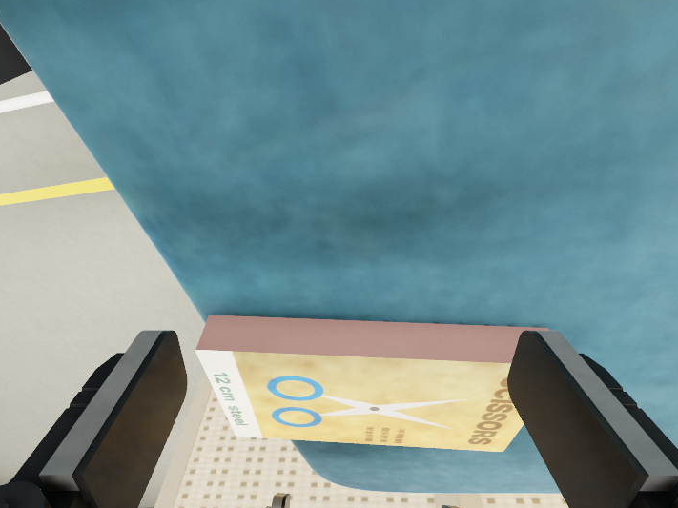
Prompt: how far the surface at 92,33 from the surface at 534,242
No need to be exact. Tell me briefly.
Response: About 0.15 metres apart.

Prompt: The surface at 492,420 or the surface at 92,33, farther from camera? Answer in a sentence.
Response: The surface at 492,420 is farther.

Prompt: Any idea how far the surface at 422,338 is from the surface at 508,39? No need to be exact. Tell me briefly.
Response: Estimated: 0.11 metres.

Prompt: If you measured from the camera, would the surface at 490,26 or the surface at 534,242 be closer? Answer in a sentence.
Response: It's the surface at 490,26.

Prompt: In terms of depth, which comes first from the camera: the surface at 508,39 or the surface at 422,338? Tell me briefly.
Response: The surface at 508,39, by the look of it.

